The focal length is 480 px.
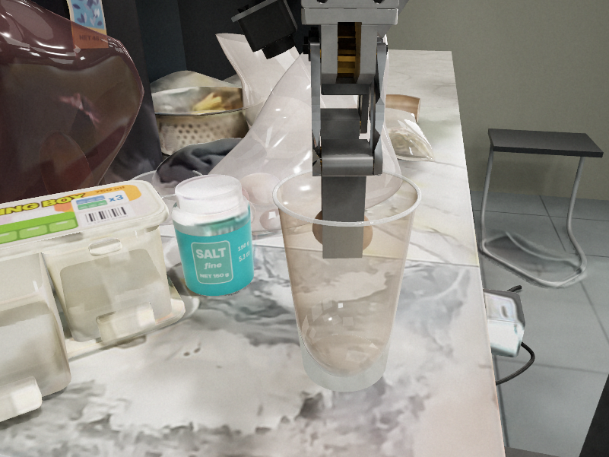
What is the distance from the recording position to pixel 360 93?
0.23m

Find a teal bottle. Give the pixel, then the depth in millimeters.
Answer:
[225, 265], 402 millimeters

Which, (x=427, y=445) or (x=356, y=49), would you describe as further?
(x=427, y=445)

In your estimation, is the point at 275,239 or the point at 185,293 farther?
the point at 275,239

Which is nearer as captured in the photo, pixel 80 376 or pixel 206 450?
pixel 206 450

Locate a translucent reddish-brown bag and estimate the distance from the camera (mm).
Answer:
(54, 125), 482 mm

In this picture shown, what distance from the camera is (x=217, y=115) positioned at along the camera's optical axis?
0.69 meters

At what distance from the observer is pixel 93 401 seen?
1.042 feet

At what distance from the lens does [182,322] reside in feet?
1.27

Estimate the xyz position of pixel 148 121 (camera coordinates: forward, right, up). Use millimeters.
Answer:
(613, -191, 132)

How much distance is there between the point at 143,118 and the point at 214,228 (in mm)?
284

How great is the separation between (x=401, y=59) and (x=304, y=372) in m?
1.46

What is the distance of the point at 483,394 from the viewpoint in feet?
1.01

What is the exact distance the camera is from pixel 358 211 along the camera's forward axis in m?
0.26

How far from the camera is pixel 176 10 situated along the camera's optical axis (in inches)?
40.98

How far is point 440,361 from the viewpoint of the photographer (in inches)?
13.20

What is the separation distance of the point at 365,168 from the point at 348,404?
0.16 metres

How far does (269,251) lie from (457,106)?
0.69m

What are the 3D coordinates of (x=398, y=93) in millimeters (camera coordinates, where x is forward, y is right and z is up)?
(1131, 221, 318)

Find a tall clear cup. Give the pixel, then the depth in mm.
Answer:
(335, 322), 282 mm
